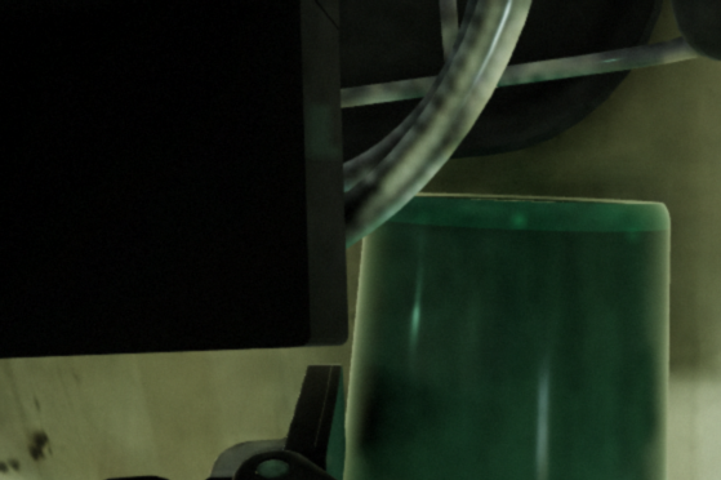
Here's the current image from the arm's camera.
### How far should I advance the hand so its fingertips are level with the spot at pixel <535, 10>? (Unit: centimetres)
2.9 centimeters

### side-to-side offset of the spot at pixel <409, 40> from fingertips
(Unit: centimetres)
2.8 centimeters to the left

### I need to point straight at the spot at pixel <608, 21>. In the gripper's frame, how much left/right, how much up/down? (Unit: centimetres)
1.6 centimeters to the right, 7.3 centimeters up

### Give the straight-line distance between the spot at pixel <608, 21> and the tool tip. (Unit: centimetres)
7.9 centimeters

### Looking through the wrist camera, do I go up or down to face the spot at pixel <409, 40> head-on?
up

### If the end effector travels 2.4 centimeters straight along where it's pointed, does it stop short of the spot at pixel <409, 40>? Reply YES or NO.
YES

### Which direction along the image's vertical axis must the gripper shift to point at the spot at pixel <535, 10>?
up

